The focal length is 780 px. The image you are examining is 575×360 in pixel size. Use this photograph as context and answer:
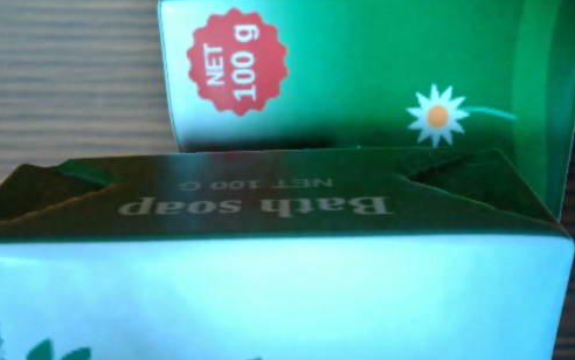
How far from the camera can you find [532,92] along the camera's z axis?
0.100 meters

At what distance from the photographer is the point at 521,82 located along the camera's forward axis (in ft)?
0.327

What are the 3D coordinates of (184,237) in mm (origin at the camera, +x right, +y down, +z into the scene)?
(-9, 5, 66)

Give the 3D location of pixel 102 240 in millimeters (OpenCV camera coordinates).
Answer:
(-16, 5, 66)

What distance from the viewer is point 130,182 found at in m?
0.078

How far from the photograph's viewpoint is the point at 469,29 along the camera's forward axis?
9.7cm

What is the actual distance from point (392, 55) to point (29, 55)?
60 mm

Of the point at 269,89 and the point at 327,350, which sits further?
the point at 269,89

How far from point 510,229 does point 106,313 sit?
0.035 meters

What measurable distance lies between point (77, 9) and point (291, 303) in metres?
0.074

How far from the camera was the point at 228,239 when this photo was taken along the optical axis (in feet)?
0.217

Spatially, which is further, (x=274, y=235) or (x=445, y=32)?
(x=445, y=32)

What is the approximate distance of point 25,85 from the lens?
4.96 inches

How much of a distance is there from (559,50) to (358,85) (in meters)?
0.025

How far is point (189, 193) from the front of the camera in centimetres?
7.5

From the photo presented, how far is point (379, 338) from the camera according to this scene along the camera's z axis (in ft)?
0.221

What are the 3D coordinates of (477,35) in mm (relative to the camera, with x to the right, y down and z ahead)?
(23, -18, 97)

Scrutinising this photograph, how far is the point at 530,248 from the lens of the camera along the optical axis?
6.5 centimetres

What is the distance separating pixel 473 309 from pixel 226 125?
45mm

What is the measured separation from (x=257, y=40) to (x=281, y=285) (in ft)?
0.134
